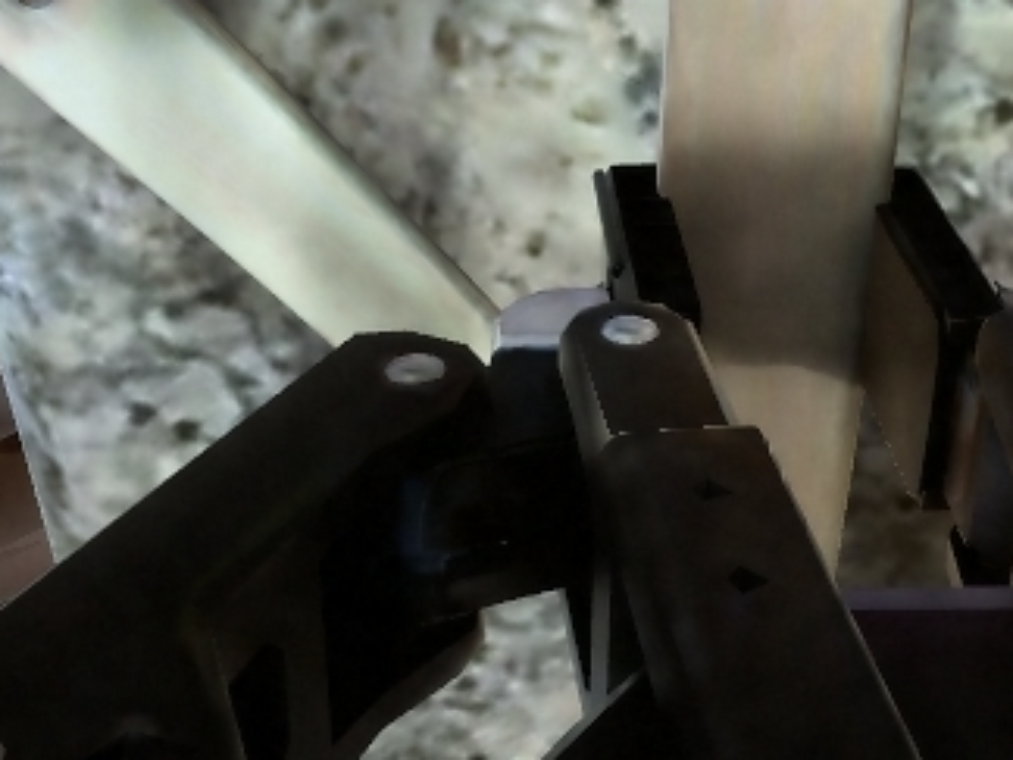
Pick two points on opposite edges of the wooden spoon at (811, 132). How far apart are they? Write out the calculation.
True span ≈ 2.5 cm
Opposite edges: (659, 115), (897, 143)
Apparent span = √((897 - 659)² + (143 - 115)²) = 240 px
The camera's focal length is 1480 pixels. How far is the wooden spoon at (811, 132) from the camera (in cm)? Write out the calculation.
Distance from the camera = focal length × true span / apparent span = 1480 × 2.5 / 240 = 15.4 cm
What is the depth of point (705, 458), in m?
0.100
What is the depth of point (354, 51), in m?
0.229
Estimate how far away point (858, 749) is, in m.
0.077
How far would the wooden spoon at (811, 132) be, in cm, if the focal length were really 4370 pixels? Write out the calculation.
Distance from the camera = focal length × true span / apparent span = 4370 × 2.5 / 240 = 45.5 cm
